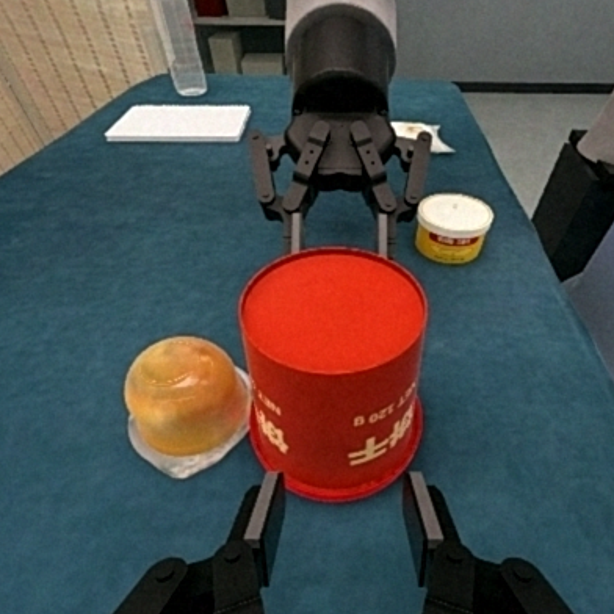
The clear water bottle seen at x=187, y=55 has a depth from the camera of 82 centimetres.
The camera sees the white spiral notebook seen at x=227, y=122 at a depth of 70 centimetres.
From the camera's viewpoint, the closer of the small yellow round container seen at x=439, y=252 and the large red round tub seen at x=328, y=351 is the large red round tub.
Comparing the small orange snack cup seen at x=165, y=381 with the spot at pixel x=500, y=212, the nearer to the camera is the small orange snack cup seen at x=165, y=381.
